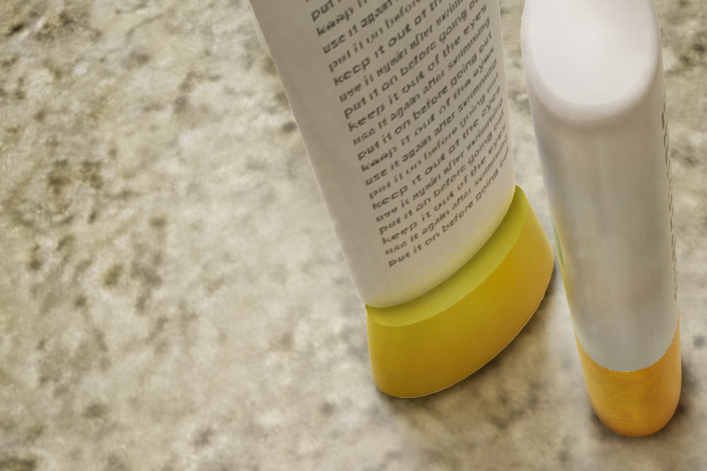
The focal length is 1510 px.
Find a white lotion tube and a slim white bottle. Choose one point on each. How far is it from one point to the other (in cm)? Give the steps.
White lotion tube: pixel (360, 20), depth ~ 27.4 cm
Slim white bottle: pixel (585, 176), depth ~ 26.0 cm
Gap across the image ~ 4.9 cm
Depth gap = 27.4 - 26.0 = 1.4 cm
Total distance = sqrt(gap across the image**2 + depth gap**2) = sqrt(4.9**2 + 1.4**2) = 5.1 cm
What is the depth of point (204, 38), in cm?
44.1
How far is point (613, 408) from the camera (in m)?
0.33
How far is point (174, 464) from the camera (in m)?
0.36
